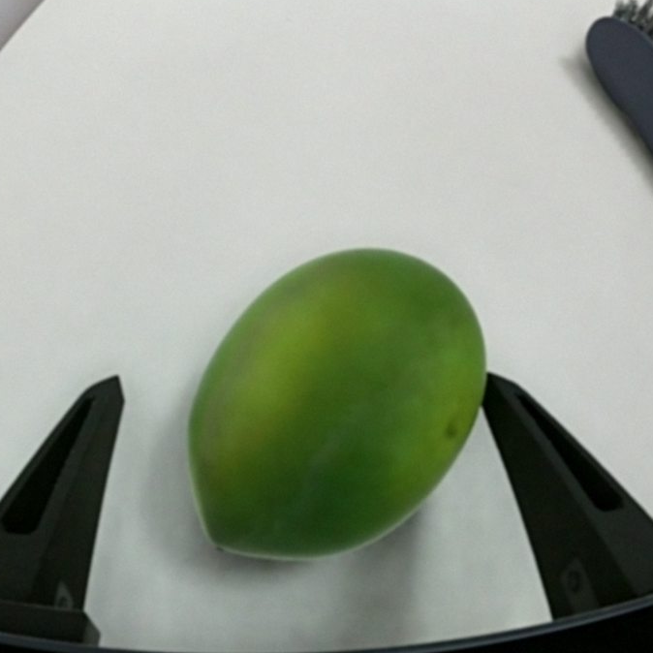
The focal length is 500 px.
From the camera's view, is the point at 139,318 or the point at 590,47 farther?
the point at 590,47

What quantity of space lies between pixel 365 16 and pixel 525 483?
0.783ft

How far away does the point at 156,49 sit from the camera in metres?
0.21

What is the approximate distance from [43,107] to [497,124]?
20.7 cm

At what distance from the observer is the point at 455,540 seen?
0.14m

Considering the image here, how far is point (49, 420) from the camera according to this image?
140 millimetres

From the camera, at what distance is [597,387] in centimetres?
16.8

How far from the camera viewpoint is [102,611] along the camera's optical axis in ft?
0.40

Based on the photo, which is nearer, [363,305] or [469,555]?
[363,305]

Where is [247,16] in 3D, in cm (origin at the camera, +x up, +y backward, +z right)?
(16.2, -22.2, -3.6)

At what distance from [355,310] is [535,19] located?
282 millimetres

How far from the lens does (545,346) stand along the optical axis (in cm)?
17.1

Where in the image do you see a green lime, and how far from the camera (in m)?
(324, 462), 0.088 m

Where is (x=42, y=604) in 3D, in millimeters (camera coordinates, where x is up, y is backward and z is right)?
(-42, -59, -43)

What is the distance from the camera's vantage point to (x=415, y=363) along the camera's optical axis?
94 millimetres

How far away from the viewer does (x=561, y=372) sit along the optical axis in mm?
168

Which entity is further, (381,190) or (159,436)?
(381,190)

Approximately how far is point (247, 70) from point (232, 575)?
0.20 metres
